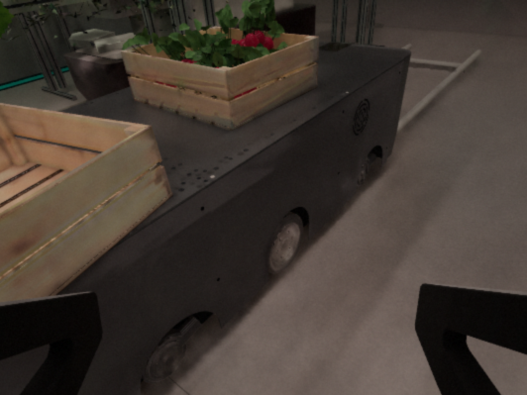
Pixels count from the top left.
Prompt: Is the point at [4, 252] inside 30 cm of the manipulator's finger tips?
A. Yes
B. No
Response: B

Prompt: How far do I need to slide sideways to line up with the point at [37, 225]?
A. right by 28.4 cm
B. left by 28.4 cm
Response: B

Prompt: How far forward of the tool tip is the point at [37, 225], along the tool axis?
A. 60.7 cm
B. 33.6 cm
C. 18.6 cm
D. 10.3 cm
Response: B

